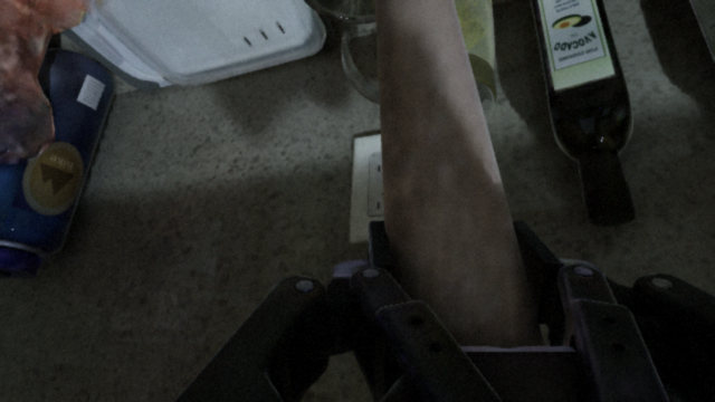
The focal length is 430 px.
### Let me check the distance from the point at (x=96, y=298) to the dark oil bottle at (x=565, y=32). Reply in plain English.
About 538 millimeters, straight-line.

### Find the distance between the dark oil bottle at (x=565, y=32) and the camera. Reply in plain English.
It's about 348 millimeters away.

### From this vantage point, how far off is the point at (x=104, y=297)? Reply in plain English.
It's about 480 millimeters away.

### Estimate how far from the lens the point at (x=96, y=298) is. Reply in plain English.
It's roughly 484 millimeters from the lens.

### Quick one: depth of the point at (x=196, y=399)? Reply in plain English.
That's 79 millimeters.

### At what distance from the camera does the point at (x=248, y=134) appear? Reply in plain English.
Roughly 509 millimeters from the viewpoint.

